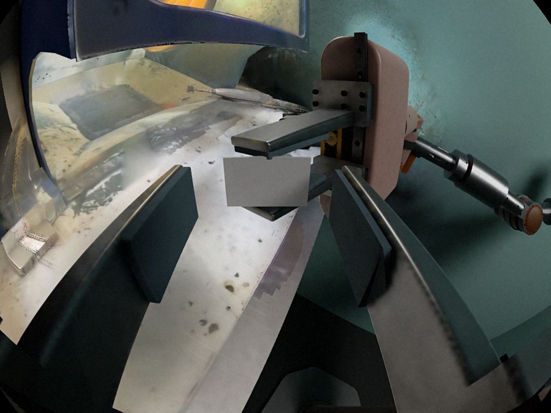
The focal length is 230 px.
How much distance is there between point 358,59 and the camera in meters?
0.11

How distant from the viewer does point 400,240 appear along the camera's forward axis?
41 mm

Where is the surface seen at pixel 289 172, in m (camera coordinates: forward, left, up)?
(0.086, -0.005, 0.013)

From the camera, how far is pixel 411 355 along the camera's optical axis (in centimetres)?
2.9

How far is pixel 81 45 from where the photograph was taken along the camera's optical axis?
50 millimetres

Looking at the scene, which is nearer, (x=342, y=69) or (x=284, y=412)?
(x=342, y=69)

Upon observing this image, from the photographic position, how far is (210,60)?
397 millimetres

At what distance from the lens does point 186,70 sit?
427 mm

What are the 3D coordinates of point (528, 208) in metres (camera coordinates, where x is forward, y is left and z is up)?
(0.225, -0.453, -0.004)

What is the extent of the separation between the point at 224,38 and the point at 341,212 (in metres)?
0.15

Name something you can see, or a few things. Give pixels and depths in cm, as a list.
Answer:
- grey rectangular slab (247, 185): 8.8 cm

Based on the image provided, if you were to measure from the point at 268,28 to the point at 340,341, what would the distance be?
119.6 cm

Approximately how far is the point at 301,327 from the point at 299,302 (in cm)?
12.8

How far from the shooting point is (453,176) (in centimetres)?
27.0

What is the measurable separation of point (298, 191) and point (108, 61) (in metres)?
0.57

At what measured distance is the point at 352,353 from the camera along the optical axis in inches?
36.66

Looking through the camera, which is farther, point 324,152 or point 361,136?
point 324,152

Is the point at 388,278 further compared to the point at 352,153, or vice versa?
the point at 352,153
